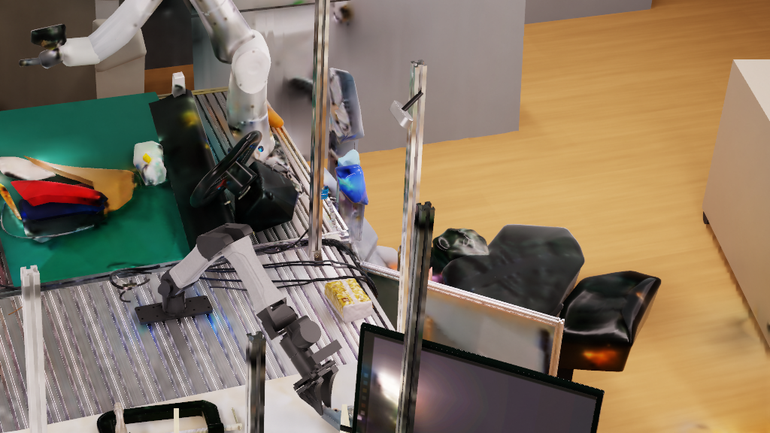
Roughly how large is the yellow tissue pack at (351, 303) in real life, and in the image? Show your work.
Physical span ≈ 13.2 cm
Edge pixels: (334, 280), (362, 318)
Span in the image = √((362 - 334)² + (318 - 280)²) = 47 px
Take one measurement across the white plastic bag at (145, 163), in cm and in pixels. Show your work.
Physical span ≈ 9.2 cm
Edge pixels: (133, 163), (163, 163)
Span in the image = 163 - 133 = 30 px
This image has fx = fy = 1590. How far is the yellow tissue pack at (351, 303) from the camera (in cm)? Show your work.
Distance from the camera = focal length · physical span / span in the image = 1590 · 13.2 / 47 = 446.6 cm
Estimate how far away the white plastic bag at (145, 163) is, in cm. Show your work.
Distance from the camera = focal length · physical span / span in the image = 1590 · 9.2 / 30 = 487.6 cm
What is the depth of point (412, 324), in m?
3.316
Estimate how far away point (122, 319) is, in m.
4.209
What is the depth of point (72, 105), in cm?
517.3
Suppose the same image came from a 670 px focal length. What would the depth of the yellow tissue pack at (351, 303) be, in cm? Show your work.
Distance from the camera = focal length · physical span / span in the image = 670 · 13.2 / 47 = 188.2 cm
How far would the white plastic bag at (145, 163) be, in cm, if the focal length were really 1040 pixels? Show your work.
Distance from the camera = focal length · physical span / span in the image = 1040 · 9.2 / 30 = 318.9 cm
